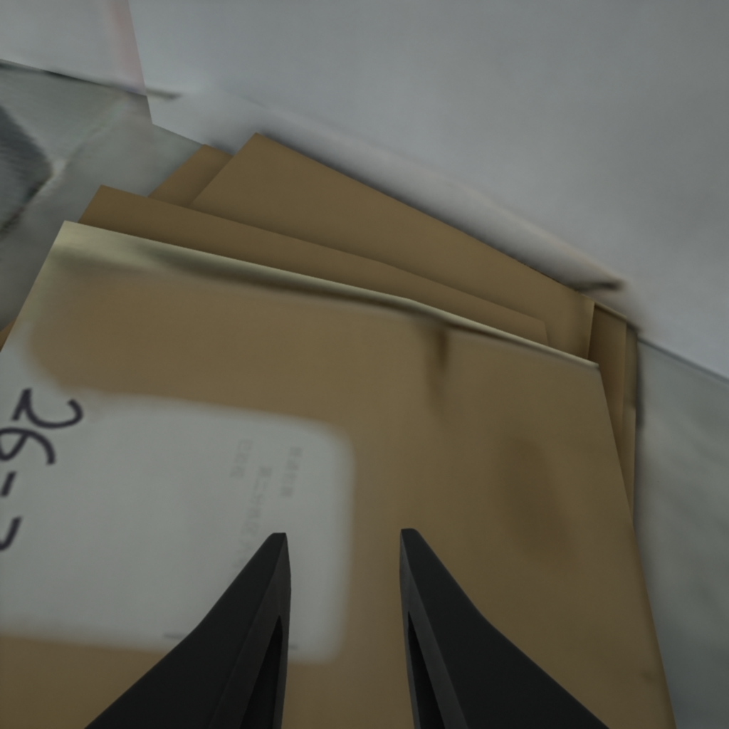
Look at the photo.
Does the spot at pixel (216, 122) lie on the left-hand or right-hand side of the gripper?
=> left
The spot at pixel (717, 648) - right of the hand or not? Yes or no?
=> Yes
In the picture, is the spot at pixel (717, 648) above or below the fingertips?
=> Below
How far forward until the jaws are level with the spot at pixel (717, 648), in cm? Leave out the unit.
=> 6.1
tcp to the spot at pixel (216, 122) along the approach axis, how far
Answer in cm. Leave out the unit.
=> 24.1
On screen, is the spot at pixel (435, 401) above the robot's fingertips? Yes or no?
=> Yes
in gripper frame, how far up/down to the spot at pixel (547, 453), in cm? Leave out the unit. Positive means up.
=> -3.7
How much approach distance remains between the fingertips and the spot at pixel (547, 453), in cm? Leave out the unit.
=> 8.5
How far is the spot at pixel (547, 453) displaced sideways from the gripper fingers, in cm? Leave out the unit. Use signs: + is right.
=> 7.6
